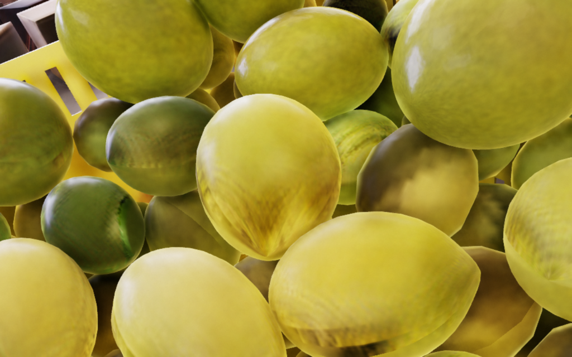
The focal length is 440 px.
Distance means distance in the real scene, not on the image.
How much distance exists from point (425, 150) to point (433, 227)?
0.133ft

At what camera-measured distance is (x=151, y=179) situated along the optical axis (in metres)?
0.168

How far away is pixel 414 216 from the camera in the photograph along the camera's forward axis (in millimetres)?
148

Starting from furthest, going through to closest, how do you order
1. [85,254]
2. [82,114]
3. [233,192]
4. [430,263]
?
[82,114], [85,254], [233,192], [430,263]

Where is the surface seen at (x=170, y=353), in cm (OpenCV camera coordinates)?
(-2.9, 4.3, 10.9)

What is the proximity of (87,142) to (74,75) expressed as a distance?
0.061 meters

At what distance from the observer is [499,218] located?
16.4 cm

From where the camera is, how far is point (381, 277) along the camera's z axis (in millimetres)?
105

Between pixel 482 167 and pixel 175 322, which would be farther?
pixel 482 167

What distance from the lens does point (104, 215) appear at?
6.70 inches

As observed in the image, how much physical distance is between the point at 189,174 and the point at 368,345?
0.097 meters

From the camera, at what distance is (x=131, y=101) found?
0.662 ft

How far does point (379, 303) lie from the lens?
0.103 metres

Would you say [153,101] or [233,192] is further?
[153,101]

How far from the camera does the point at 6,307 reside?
0.441 feet

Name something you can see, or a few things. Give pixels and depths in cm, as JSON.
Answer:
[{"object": "dark green fruit", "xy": [86, 205], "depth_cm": 17.0}]

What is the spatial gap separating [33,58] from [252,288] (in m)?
0.183

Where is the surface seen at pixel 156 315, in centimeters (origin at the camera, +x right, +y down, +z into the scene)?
(-3.3, 3.5, 11.3)
